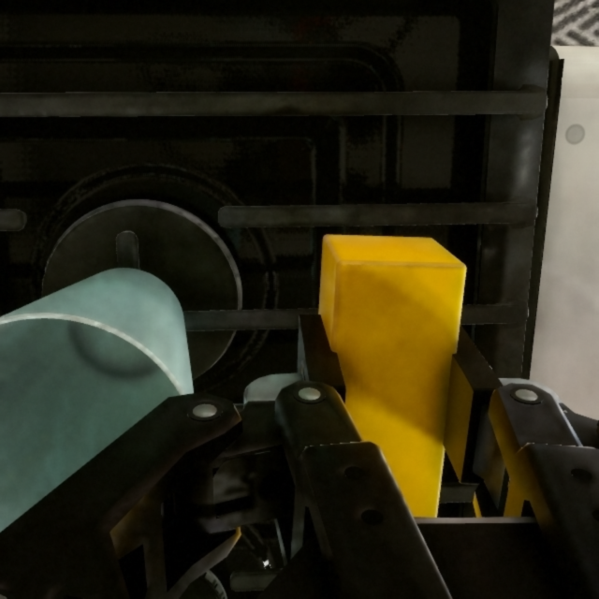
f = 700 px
I want to know how far the stove grate located at (508, 194) is from the camera.
a) 11.4 centimetres
b) 33.4 centimetres
c) 19.6 centimetres
d) 57.2 centimetres
b

Where along the depth axis is the spot at (272, 189), counting from the camera?
a) 18.0 centimetres
b) 83.1 centimetres
c) 38.7 centimetres
d) 8.4 centimetres
c

Now find how far the stove grate located at (508, 194) is from the spot at (256, 168).
a) 13.5 centimetres
b) 9.0 centimetres
a

Is it the spot at (43, 477) or the spot at (484, 444) that's farther from the camera?
a) the spot at (43, 477)
b) the spot at (484, 444)
a

Need depth of the spot at (460, 512) from the camera.
a) 19.1 centimetres
b) 39.0 centimetres
c) 79.5 centimetres
b

Can you tell how far the spot at (47, 218) is from the camera?
a) 75.3 centimetres
b) 38.4 centimetres
c) 19.6 centimetres
b

For my depth test, please say which of the spot at (256, 168) and the spot at (75, 2) is the farther object.
a) the spot at (75, 2)
b) the spot at (256, 168)
b

What's the distance between the spot at (484, 444) and the spot at (75, 2)?
a) 29.4 centimetres
b) 60.6 centimetres
a

